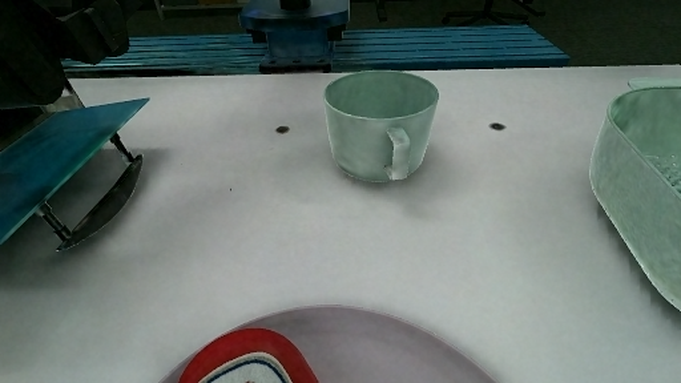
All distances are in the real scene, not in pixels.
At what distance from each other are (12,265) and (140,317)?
6.24 inches

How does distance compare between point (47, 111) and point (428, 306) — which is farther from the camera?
point (47, 111)

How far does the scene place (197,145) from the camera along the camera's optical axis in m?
0.484

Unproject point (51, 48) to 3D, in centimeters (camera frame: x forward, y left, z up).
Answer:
(26.9, 22.1, 10.9)

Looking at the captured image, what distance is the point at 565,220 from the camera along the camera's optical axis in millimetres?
350

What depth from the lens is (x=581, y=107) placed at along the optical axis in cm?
52.5

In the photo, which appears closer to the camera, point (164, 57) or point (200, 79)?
point (200, 79)

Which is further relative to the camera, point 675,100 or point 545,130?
point 545,130

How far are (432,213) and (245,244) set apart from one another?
0.629ft

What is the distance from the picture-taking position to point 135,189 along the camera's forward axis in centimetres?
41.5

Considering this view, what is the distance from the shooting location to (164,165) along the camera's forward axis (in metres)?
0.451

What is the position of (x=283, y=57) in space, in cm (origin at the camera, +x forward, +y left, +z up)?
(70.2, 11.3, 26.7)

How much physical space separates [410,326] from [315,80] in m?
0.498

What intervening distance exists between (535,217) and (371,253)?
172 millimetres

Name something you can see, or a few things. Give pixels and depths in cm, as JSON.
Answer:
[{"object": "pale green cup", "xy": [374, 149], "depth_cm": 36.6}]

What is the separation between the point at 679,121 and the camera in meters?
0.363

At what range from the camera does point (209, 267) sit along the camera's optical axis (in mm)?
322

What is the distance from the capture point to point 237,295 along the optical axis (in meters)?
0.298
